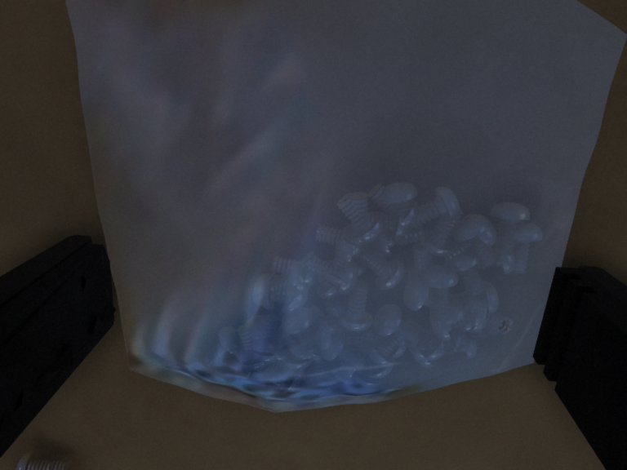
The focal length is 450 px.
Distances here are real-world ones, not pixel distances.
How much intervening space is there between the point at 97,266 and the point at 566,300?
6.8 centimetres

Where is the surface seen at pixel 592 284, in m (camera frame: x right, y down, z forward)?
(0.038, 0.007, 0.063)

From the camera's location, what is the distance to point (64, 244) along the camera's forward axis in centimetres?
6.8

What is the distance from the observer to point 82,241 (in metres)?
0.069

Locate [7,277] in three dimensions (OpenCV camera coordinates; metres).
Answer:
(-0.039, 0.005, 0.058)

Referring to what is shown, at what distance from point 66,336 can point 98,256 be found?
1.3cm

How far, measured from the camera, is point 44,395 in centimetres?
5.8

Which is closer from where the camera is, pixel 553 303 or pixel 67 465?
pixel 553 303

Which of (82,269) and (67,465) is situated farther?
(67,465)

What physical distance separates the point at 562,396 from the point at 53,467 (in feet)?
0.315

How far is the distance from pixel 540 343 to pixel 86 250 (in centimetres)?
7.1

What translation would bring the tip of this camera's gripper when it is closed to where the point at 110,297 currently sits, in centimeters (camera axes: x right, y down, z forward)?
(-3.5, 0.0, 0.2)

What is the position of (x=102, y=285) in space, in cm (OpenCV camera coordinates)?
(-3.3, 0.8, 7.0)

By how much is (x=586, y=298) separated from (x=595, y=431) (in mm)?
16

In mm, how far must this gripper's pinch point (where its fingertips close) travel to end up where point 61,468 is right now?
69

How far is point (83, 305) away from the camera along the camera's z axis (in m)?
0.066

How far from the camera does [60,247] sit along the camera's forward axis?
67 millimetres

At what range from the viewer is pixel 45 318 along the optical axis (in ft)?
0.185

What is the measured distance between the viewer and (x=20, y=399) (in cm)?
5.2

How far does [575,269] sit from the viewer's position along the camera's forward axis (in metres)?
0.067

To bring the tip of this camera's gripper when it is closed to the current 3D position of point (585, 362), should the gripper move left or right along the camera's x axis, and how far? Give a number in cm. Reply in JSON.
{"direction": "right", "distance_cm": 3.3}

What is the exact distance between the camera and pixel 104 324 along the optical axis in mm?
73

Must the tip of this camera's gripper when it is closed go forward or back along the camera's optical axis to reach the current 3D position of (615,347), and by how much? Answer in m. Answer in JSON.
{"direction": "back", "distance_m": 0.019}
